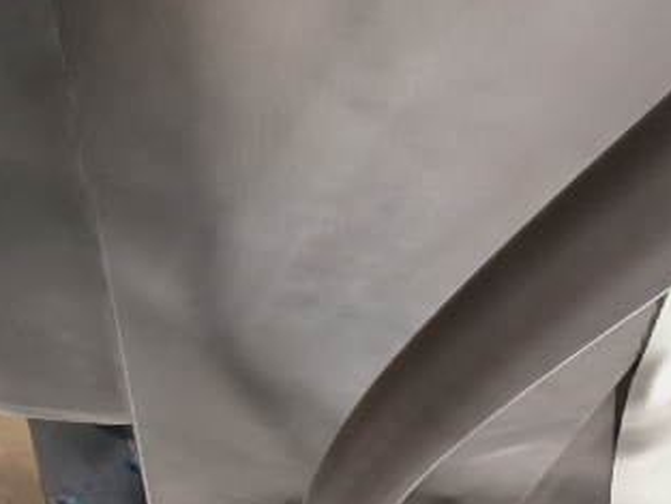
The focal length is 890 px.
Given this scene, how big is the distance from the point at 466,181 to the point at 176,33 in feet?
0.130

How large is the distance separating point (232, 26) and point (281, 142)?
18mm

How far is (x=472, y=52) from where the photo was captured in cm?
9.6

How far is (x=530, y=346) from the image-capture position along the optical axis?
3.9 centimetres

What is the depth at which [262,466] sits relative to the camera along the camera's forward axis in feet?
0.617

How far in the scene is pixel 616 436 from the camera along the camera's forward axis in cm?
17.4

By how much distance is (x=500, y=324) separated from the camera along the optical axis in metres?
0.040

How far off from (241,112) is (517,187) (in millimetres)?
36

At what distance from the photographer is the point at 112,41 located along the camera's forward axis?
9.7cm

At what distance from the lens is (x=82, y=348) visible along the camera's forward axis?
168mm

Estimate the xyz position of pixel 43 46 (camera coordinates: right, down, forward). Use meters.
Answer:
(-0.035, -0.025, 0.109)

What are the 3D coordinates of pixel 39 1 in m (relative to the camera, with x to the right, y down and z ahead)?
(-0.034, -0.028, 0.103)

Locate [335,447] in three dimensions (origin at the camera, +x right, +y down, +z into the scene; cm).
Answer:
(0.0, 1.2, 5.5)

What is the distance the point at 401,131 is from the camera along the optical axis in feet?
0.347

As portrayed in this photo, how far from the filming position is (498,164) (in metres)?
0.109
